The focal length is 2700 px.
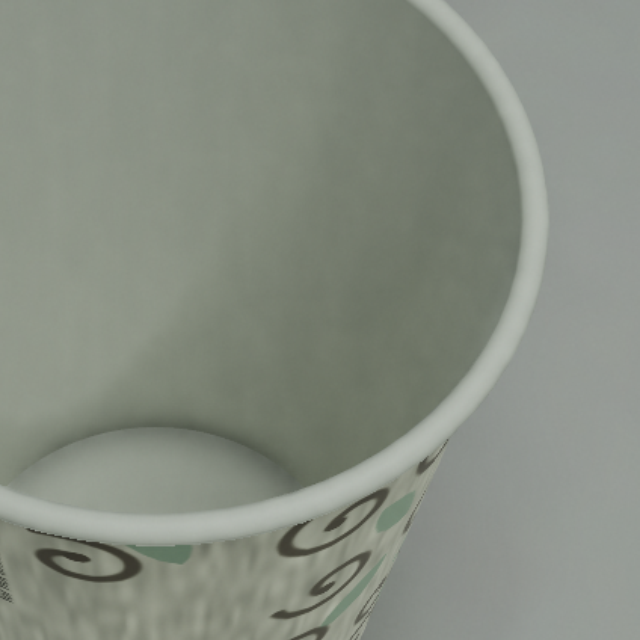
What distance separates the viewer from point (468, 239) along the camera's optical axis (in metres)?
0.341

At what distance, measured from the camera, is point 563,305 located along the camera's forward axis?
1.465 ft

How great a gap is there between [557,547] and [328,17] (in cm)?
11.3

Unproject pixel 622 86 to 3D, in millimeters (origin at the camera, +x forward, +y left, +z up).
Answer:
(472, -53, 41)

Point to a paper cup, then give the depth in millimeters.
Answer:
[228, 412], 416 millimeters

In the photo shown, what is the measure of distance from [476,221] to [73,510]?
73 millimetres

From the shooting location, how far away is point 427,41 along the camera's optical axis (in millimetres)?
336

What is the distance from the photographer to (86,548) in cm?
30.4

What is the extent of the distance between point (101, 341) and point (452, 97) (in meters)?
0.089

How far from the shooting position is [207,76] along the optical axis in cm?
36.1

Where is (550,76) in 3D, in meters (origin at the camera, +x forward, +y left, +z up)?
(0.472, -0.040, 0.043)

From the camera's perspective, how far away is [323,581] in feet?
1.080

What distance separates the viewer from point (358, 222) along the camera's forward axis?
36.8cm

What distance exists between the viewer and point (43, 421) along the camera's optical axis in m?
0.411

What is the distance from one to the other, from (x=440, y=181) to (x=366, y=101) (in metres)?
0.015
